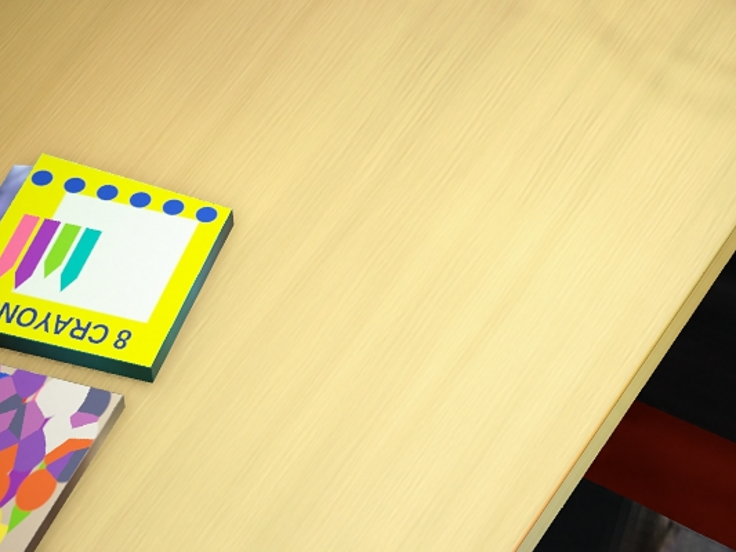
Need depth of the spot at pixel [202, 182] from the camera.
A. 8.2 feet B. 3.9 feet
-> A.
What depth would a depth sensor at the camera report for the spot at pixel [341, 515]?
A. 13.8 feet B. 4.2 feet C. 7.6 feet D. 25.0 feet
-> C.
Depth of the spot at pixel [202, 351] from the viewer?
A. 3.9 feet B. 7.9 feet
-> B.
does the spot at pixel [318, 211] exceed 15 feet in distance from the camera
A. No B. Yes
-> A.
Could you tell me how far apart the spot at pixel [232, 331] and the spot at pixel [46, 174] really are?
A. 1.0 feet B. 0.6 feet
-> B.
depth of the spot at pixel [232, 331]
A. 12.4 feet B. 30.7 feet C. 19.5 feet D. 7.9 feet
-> D.
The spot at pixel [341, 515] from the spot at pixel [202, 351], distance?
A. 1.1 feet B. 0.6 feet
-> B.
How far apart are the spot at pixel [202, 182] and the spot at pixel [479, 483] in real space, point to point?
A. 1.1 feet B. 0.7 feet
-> A.
